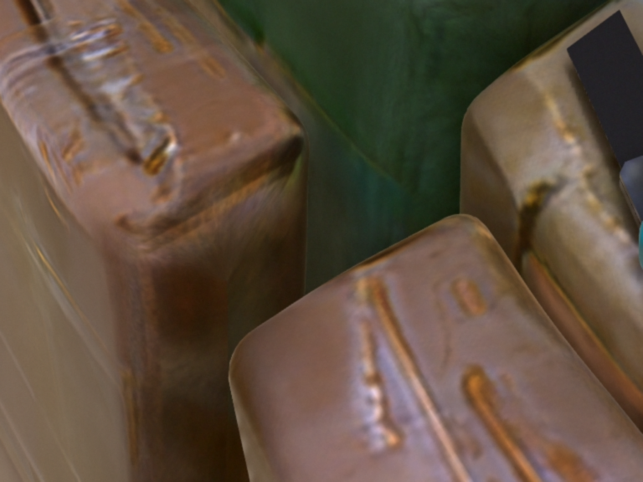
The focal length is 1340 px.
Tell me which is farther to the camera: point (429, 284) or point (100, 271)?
point (100, 271)

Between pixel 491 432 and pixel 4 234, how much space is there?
9.68 inches

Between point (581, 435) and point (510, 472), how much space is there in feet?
0.058

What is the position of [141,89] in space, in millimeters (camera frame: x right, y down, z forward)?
(-52, -43, 384)

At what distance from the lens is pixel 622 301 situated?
1.044ft

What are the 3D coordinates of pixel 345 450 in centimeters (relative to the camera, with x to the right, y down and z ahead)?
(0.5, 4.5, 28.8)

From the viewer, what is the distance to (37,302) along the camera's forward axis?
0.467 metres

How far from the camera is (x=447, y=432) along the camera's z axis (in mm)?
289

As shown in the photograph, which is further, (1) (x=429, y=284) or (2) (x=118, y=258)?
(2) (x=118, y=258)

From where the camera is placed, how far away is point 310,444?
11.43 inches

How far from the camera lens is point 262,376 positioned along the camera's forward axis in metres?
0.303

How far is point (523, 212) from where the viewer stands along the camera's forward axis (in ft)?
1.133

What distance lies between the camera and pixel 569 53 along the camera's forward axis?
0.353 metres

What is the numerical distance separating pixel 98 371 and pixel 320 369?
5.41 inches

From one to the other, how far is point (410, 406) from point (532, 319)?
0.037 meters

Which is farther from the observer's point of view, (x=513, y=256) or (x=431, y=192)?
(x=431, y=192)

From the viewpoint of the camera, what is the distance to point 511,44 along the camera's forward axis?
15.12 inches

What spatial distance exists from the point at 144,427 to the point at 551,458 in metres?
0.163

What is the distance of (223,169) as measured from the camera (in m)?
0.363

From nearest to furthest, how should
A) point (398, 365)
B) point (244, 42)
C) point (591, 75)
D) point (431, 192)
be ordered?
point (398, 365)
point (591, 75)
point (431, 192)
point (244, 42)

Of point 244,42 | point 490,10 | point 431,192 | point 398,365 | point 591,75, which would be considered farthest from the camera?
point 244,42

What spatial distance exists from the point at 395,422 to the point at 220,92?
127mm

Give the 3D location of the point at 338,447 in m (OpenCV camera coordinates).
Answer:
(0.004, 0.044, 0.289)
